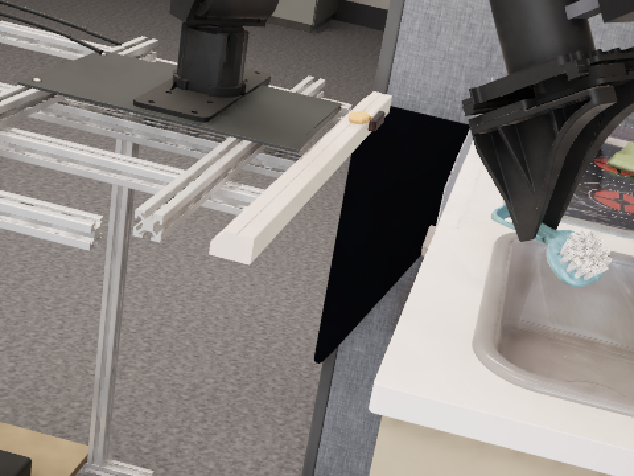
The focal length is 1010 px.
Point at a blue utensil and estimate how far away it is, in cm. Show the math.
Pixel: (571, 246)
Endpoints: (546, 252), (610, 263)
Size in pixels = sqrt((610 - 546)^2 + (263 - 252)^2) = 65 px
Actual size: about 4.0 cm
Distance from the camera = focal length * actual size / size in pixels = 1010 * 4.0 / 65 = 62.2 cm
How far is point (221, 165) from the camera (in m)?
0.80
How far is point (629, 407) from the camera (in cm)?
57.0
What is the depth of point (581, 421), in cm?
55.5
